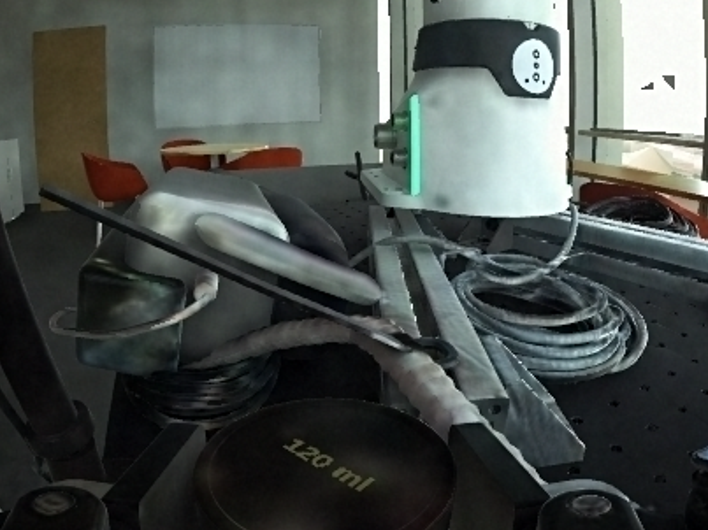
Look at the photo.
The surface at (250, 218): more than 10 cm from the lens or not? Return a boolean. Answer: true
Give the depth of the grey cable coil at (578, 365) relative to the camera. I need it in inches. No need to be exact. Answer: It's 8 in away.
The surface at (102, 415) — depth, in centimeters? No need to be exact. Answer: It's roughly 156 cm from the lens.
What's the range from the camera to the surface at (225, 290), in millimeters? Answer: 236 mm from the camera.
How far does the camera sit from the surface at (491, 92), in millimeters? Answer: Depth: 324 mm.
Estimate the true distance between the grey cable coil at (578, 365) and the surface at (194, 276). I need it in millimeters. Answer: It comes to 188 mm.
